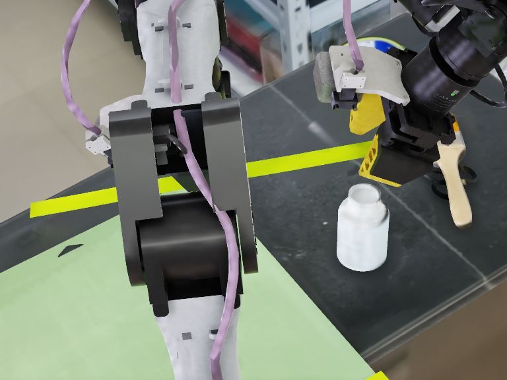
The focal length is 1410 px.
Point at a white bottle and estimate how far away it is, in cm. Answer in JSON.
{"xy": [357, 242], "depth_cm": 141.5}
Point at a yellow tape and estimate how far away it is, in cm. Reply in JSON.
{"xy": [289, 165], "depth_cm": 136.6}
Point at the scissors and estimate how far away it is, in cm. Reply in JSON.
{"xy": [438, 193], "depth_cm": 150.5}
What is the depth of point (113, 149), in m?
0.961
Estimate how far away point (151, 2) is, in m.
1.116
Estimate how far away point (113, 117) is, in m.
0.969
